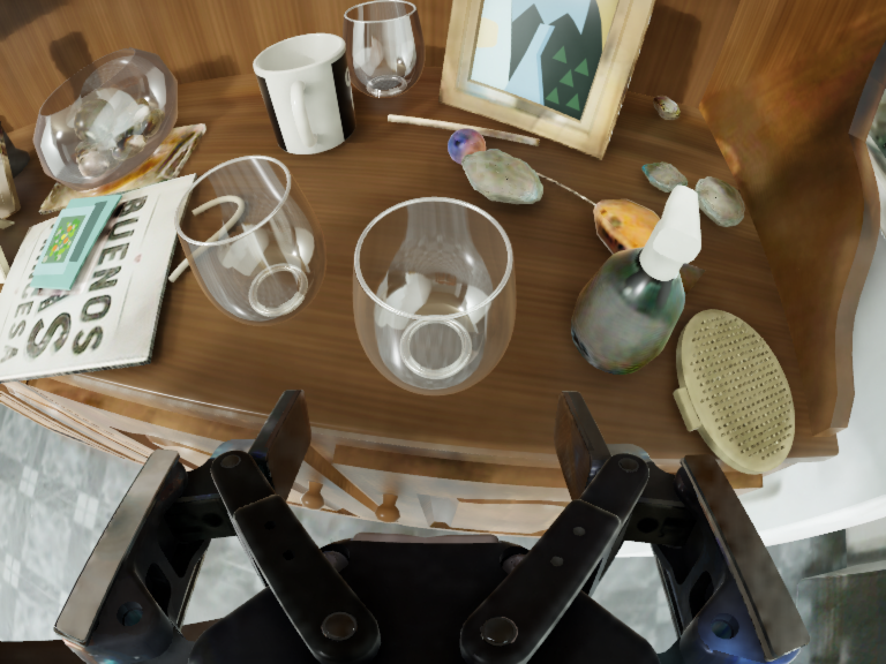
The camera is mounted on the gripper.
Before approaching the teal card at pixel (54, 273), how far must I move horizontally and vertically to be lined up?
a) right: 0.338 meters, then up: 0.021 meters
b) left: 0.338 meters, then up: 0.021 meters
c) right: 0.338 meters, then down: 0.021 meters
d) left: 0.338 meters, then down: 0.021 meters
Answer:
b) left: 0.338 meters, then up: 0.021 meters
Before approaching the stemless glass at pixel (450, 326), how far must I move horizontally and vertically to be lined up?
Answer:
right: 0.007 meters, then up: 0.016 meters
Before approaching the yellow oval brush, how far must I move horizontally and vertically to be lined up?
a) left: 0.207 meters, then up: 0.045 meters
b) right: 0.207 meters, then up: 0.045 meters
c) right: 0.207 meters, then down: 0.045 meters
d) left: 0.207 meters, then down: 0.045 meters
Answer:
c) right: 0.207 meters, then down: 0.045 meters
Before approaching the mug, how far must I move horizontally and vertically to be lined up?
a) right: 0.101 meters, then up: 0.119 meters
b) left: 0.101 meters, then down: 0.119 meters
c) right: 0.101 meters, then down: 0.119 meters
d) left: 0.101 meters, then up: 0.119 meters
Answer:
d) left: 0.101 meters, then up: 0.119 meters
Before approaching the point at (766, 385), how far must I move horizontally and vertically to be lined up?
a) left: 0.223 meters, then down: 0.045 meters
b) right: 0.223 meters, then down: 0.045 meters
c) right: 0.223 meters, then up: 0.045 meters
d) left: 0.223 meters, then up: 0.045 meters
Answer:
b) right: 0.223 meters, then down: 0.045 meters
